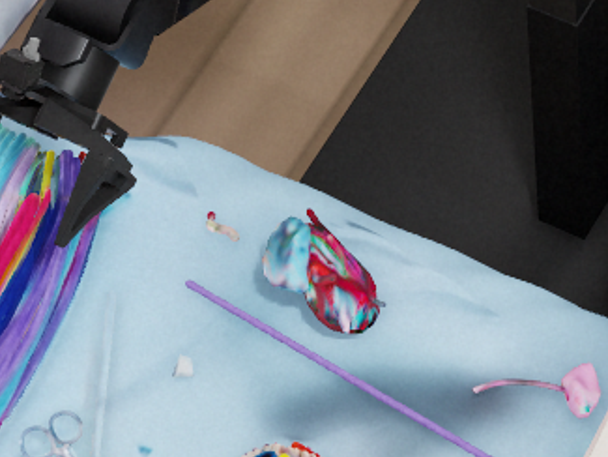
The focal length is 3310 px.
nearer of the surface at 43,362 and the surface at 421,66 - the surface at 43,362
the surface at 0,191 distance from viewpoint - 2.63m
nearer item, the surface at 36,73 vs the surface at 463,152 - the surface at 36,73
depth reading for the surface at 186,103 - 3.61m
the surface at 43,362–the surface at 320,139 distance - 1.03m
